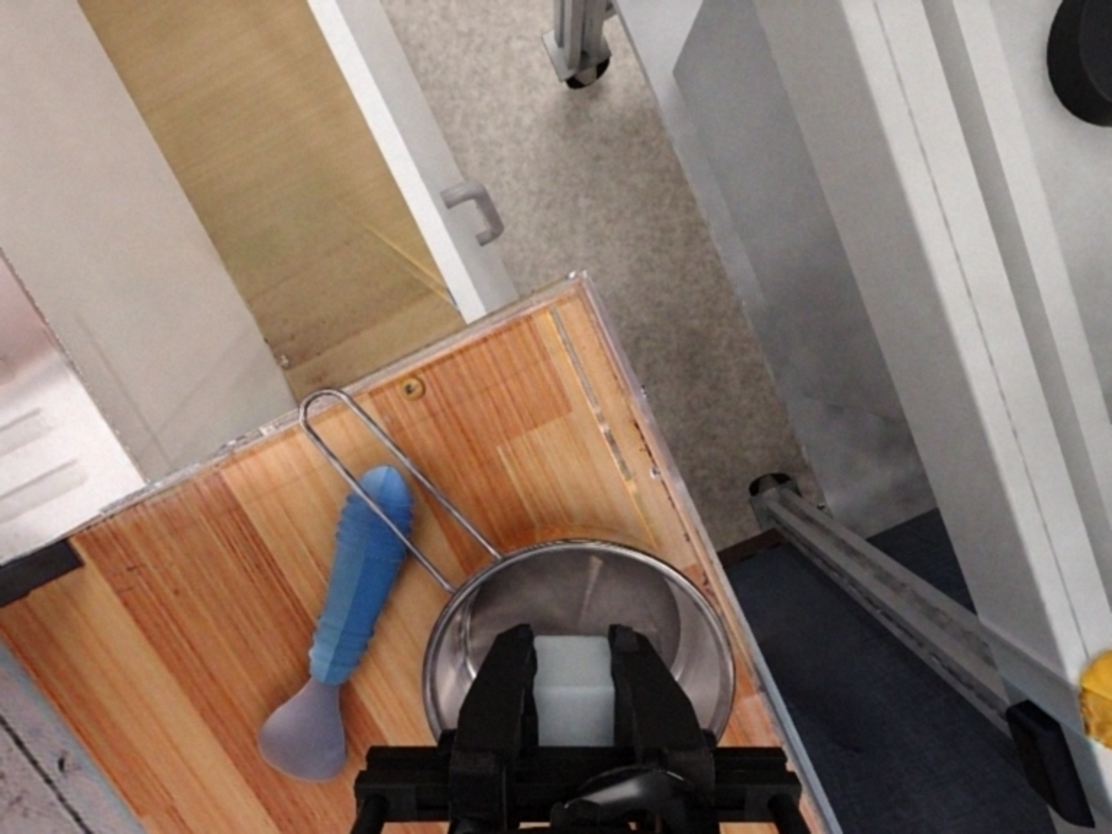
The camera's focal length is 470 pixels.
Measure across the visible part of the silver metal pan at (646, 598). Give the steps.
Physical span ≈ 7.0 cm
Edges: (430, 731), (530, 530)
Span in the image = √((530 − 430)² + (731 − 530)²) = 225 px
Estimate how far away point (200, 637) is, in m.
0.178
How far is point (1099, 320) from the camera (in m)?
0.193
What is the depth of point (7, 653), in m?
0.177
